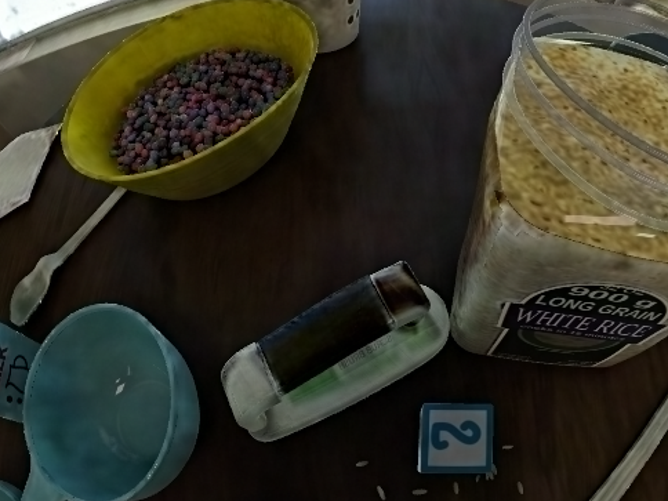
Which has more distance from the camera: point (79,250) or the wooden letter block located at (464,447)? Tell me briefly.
Point (79,250).

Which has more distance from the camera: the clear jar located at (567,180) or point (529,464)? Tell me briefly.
Point (529,464).

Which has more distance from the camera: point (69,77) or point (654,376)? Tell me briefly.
Point (69,77).

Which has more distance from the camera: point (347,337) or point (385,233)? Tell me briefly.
Point (385,233).

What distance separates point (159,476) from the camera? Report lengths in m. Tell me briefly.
0.156 m.

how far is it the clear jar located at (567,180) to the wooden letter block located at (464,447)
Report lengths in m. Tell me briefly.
That's roughly 0.115 m.

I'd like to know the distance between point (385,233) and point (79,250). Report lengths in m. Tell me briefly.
~0.214 m

